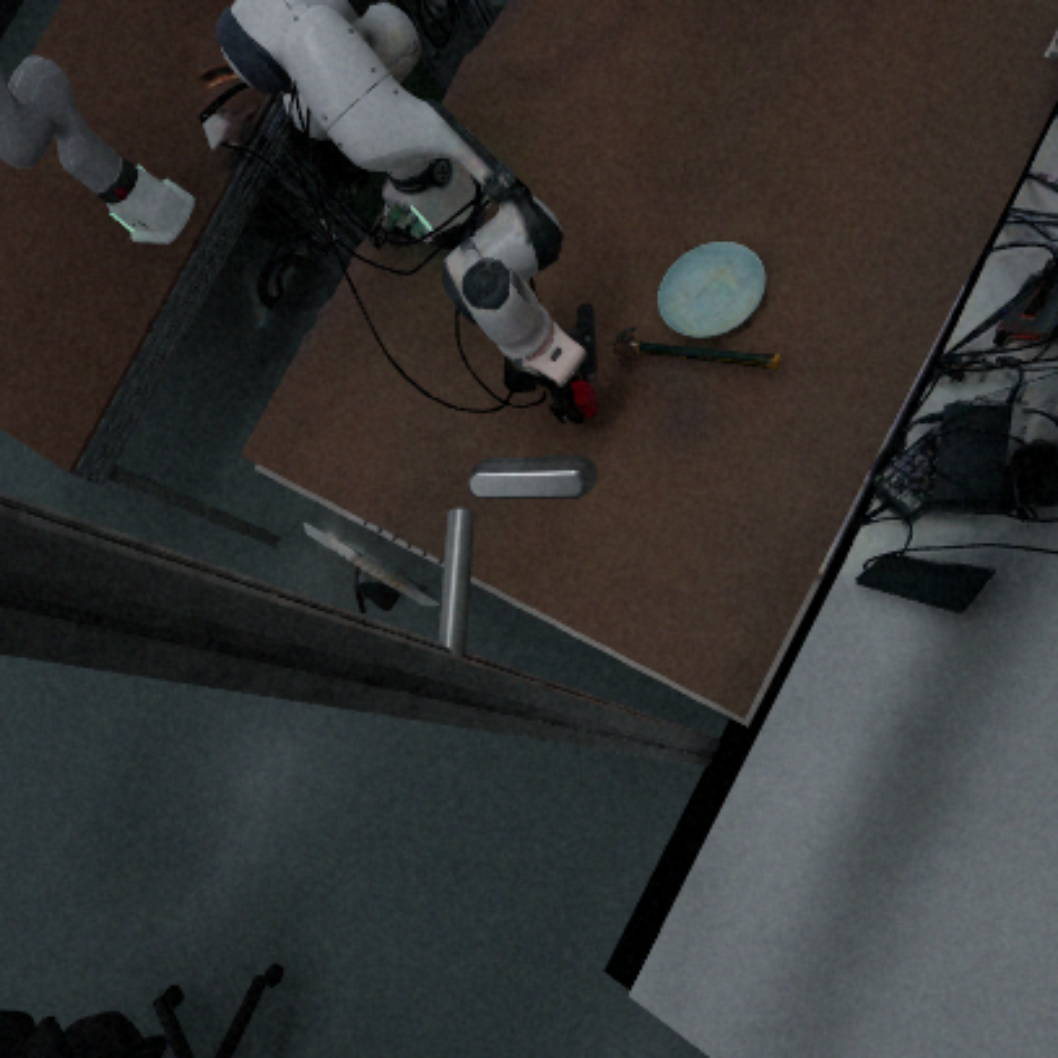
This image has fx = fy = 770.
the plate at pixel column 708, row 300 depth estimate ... 134cm
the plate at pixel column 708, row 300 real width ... 18cm
